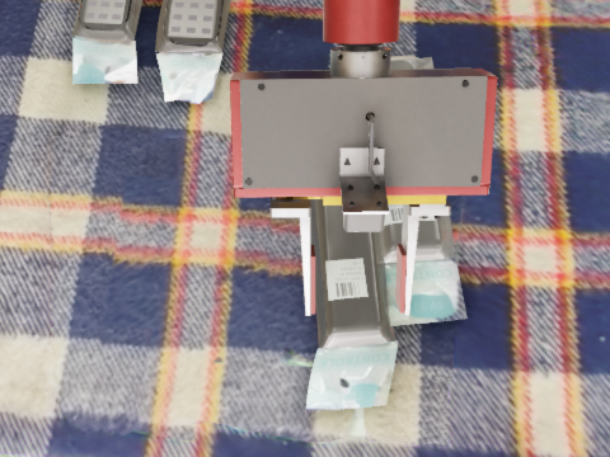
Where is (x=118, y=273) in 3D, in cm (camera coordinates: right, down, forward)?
(-13.8, 3.3, 60.4)

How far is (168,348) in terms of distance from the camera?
0.584 meters

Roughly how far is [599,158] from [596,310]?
124 millimetres

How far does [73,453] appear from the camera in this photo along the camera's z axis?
0.555 metres

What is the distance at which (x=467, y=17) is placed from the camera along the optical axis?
0.696 meters

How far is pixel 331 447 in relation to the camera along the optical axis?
0.561m

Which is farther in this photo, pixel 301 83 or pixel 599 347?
pixel 599 347

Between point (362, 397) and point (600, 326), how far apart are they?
0.182m

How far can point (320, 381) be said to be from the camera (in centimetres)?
56.4

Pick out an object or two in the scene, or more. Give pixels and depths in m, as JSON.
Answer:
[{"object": "packaged remote", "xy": [101, 57], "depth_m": 0.660}]

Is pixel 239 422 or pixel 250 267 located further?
pixel 250 267

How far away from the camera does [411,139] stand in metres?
0.506

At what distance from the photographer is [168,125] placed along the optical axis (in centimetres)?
65.3

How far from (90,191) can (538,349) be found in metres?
0.352

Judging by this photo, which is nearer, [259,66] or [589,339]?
[589,339]

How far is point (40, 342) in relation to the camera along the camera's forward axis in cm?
58.4

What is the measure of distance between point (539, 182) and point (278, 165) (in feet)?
0.773

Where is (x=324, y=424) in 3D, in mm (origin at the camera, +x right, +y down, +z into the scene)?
(13, 135, 566)
